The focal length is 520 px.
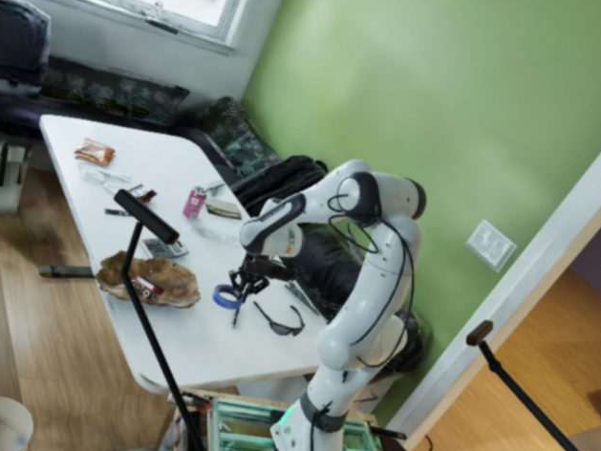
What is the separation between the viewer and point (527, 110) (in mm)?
1970

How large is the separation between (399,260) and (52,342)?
1753 millimetres

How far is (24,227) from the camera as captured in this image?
2742 mm

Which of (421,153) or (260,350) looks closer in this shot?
(260,350)

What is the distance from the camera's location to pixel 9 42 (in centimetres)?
242.4

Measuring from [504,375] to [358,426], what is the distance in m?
0.499

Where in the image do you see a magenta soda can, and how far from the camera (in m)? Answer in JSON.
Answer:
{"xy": [192, 208], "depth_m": 2.066}

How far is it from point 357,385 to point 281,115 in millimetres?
2277

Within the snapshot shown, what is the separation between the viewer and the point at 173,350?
58.07 inches

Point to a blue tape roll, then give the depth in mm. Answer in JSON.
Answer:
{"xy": [225, 288], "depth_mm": 1646}

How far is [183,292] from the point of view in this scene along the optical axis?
165.7cm

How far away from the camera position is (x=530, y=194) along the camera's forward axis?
1933 mm

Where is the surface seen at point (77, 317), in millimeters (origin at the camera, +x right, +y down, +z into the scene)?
(-1018, 422, 2402)

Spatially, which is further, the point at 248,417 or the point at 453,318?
the point at 453,318

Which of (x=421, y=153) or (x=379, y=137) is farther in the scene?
(x=379, y=137)

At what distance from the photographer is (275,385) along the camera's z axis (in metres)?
2.243

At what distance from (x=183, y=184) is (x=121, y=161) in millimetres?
274

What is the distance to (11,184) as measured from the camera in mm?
2679

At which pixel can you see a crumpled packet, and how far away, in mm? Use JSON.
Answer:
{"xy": [108, 154], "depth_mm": 2200}

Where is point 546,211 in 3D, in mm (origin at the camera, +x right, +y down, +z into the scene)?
(882, -50, 1883)
